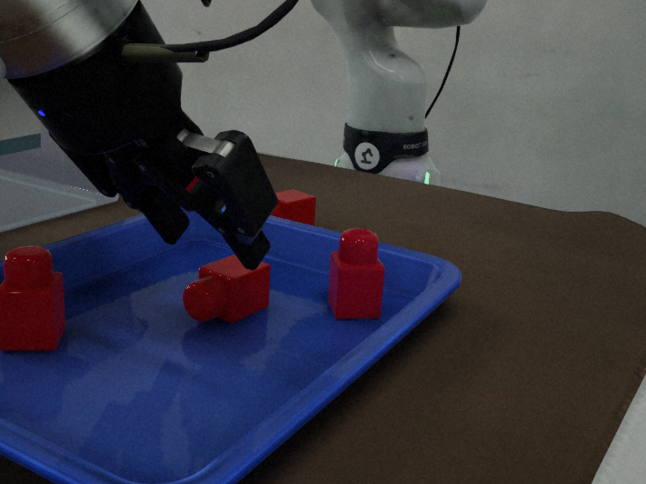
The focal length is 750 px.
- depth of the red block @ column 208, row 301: 0.47 meters
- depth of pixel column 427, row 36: 1.49 meters
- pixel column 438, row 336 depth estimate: 0.50 meters
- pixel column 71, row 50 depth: 0.32 meters
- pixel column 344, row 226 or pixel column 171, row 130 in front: Pixel column 171, row 130
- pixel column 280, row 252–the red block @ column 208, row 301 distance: 0.14 meters
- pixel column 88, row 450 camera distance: 0.36 meters
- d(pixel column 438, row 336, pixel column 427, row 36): 1.10 meters
